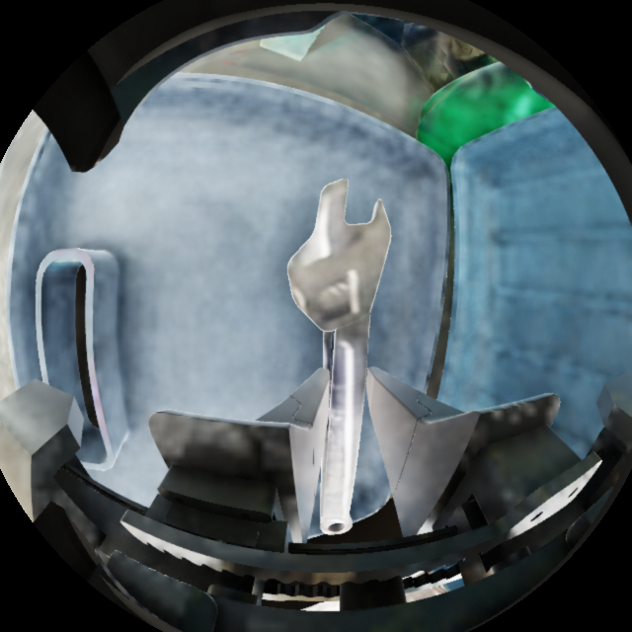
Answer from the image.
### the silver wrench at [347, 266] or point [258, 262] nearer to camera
silver wrench at [347, 266]

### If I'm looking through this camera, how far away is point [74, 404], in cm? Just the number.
3.0

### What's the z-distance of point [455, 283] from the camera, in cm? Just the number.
13.1

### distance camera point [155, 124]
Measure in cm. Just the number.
8.2

